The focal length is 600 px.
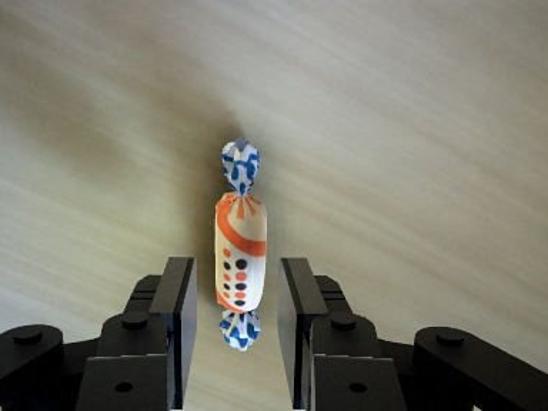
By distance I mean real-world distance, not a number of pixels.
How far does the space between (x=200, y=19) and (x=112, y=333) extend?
76 mm

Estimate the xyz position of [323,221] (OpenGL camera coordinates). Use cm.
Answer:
(1.4, -0.5, -17.8)

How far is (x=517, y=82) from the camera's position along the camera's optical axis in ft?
0.511

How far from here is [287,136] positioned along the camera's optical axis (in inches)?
6.35

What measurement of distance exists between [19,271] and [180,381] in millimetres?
86

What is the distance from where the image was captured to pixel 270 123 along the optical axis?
159 mm

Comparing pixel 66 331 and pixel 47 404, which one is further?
pixel 66 331

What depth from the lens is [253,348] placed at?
208 millimetres

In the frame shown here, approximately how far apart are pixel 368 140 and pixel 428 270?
52mm

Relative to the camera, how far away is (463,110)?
160mm

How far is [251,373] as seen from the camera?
0.215 meters

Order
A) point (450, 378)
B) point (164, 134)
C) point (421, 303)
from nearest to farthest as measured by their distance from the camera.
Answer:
1. point (450, 378)
2. point (164, 134)
3. point (421, 303)

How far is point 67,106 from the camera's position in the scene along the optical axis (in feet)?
0.502

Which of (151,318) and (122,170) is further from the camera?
(122,170)

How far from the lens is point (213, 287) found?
19.1 centimetres

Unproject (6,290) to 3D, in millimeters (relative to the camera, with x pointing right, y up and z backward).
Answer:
(-85, -27, -188)

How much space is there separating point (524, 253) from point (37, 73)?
14.9 centimetres

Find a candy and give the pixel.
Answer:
[237, 160]
